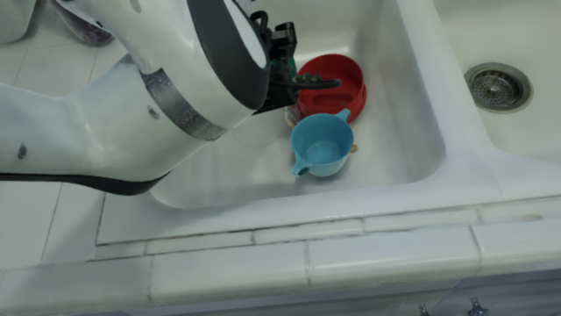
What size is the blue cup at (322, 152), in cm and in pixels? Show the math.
Actual size: about 10.2 cm
Endpoints: (321, 113), (323, 176)
Apparent size = sqrt((323 - 321)^2 + (176 - 113)^2) = 63 px
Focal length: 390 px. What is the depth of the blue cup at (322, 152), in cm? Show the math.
Depth = focal length * actual size / apparent size = 390 * 10.2 / 63 = 63.1 cm
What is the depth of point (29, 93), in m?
0.261
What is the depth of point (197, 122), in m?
0.287
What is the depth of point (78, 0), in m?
0.256
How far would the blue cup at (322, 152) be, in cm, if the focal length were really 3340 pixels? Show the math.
Depth = focal length * actual size / apparent size = 3340 * 10.2 / 63 = 540.8 cm
